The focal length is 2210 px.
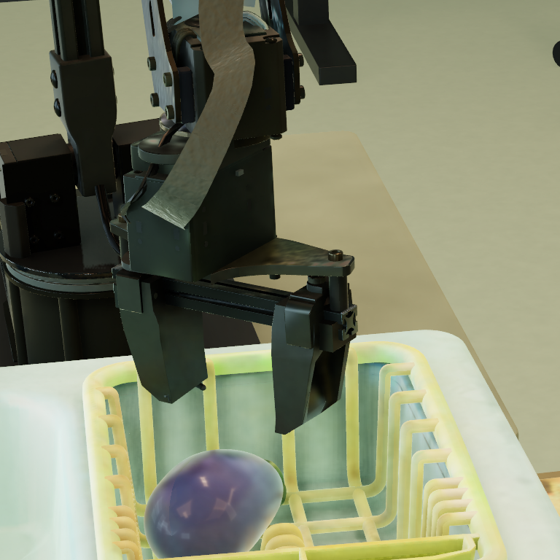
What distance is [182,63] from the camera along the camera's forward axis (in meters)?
0.735

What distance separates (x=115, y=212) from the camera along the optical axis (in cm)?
108.3

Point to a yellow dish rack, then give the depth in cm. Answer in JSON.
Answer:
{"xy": [461, 499], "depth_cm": 73.9}

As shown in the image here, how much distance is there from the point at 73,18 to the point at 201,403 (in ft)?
0.789

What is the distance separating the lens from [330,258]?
751mm

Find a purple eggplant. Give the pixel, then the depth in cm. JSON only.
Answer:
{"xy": [243, 503], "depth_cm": 78.4}

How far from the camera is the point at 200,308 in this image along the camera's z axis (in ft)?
2.586

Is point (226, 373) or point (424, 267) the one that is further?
point (424, 267)

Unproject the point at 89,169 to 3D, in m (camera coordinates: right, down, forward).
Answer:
(-0.090, -0.052, 1.043)

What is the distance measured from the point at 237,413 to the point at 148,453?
38 mm

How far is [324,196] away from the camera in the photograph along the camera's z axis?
4.393ft

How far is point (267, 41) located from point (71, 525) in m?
0.179

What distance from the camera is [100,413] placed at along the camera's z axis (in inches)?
31.95

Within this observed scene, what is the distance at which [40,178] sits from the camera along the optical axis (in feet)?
3.406

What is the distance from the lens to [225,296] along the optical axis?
78.0cm

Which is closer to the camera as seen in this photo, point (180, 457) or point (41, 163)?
point (180, 457)

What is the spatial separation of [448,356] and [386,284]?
0.341 metres

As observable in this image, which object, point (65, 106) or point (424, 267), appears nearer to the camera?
point (65, 106)

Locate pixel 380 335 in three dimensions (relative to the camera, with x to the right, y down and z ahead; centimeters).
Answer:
(4.1, 2.2, 88.7)
